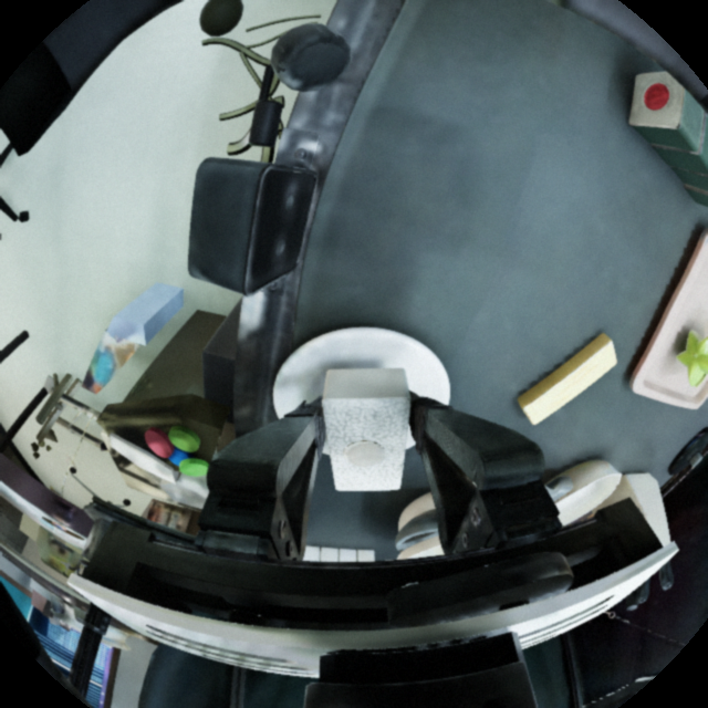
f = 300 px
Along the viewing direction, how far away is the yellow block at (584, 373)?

approximately 0.16 metres

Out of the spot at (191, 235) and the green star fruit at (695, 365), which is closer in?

the spot at (191, 235)

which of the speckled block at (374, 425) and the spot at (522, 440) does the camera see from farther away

the speckled block at (374, 425)

